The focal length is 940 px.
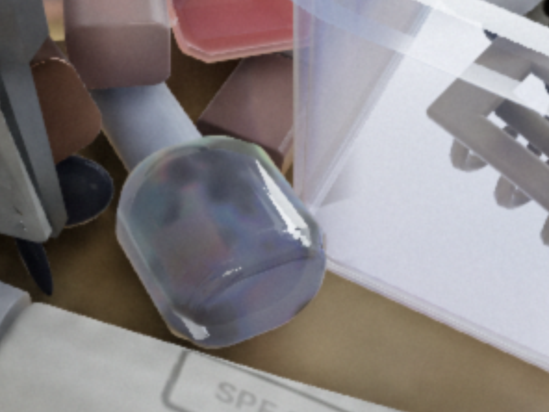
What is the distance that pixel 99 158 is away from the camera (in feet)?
0.66

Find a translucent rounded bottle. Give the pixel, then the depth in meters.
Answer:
(217, 227), 0.159 meters

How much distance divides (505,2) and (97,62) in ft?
0.30

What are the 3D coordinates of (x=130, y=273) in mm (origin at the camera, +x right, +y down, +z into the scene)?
(-28, 13, 183)

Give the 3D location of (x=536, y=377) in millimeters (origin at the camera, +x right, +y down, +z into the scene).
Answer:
(51, 34, 182)

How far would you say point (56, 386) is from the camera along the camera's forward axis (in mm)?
141

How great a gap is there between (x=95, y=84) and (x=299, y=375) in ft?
0.23

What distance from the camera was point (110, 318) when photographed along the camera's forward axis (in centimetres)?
17.6

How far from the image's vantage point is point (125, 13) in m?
0.17

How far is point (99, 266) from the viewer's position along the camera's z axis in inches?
7.21

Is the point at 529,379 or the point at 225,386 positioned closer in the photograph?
the point at 225,386

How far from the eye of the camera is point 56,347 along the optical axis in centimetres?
14.5

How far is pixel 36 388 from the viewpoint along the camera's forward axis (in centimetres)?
14.0

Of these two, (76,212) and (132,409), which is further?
(76,212)

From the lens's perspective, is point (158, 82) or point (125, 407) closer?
point (125, 407)

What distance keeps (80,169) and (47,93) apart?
1.7 centimetres

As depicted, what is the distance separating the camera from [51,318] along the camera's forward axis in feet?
0.49
